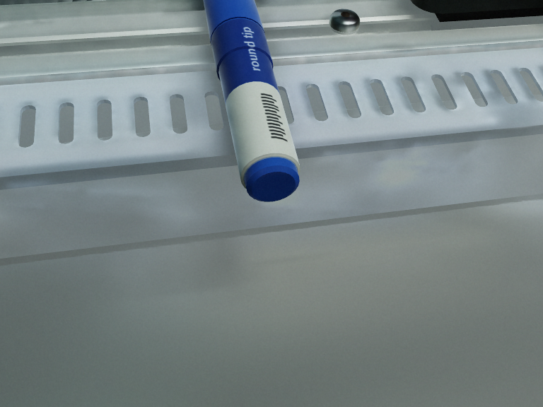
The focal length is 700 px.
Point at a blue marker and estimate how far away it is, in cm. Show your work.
Position in the image: (250, 126)
Endpoints: (227, 115), (282, 103)
Size in pixels = √((282 − 227)² + (115 − 103)²) = 56 px
Physical size ≈ 1.6 cm
Distance from the camera = focal length × physical size ÷ size in pixels = 700 × 1.6 ÷ 56 = 20.0 cm
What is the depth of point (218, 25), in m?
0.221
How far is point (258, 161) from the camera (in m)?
0.184
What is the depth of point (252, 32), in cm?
21.7
